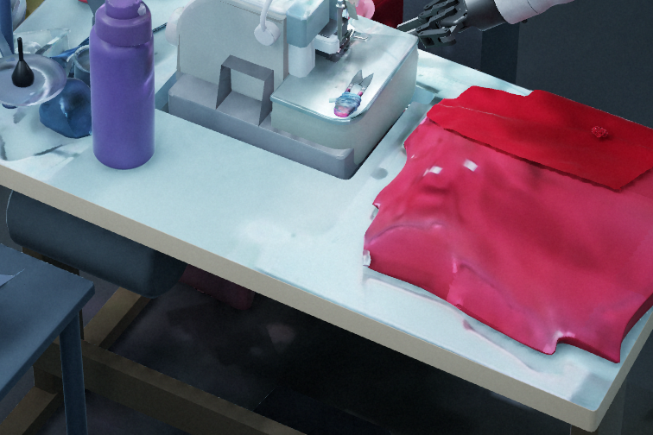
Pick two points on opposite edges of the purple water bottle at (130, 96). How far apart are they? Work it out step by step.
Physical span ≈ 9.1 cm
Edge pixels: (90, 97), (154, 96)
Apparent span = √((154 − 90)² + (97 − 96)²) = 64 px
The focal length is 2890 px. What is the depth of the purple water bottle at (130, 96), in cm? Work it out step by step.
Depth = focal length × physical span / apparent span = 2890 × 9.1 / 64 = 410.9 cm
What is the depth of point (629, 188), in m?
4.127
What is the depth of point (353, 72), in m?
4.210
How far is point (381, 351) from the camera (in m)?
4.939
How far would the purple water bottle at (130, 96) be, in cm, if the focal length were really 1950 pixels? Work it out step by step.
Depth = focal length × physical span / apparent span = 1950 × 9.1 / 64 = 277.3 cm
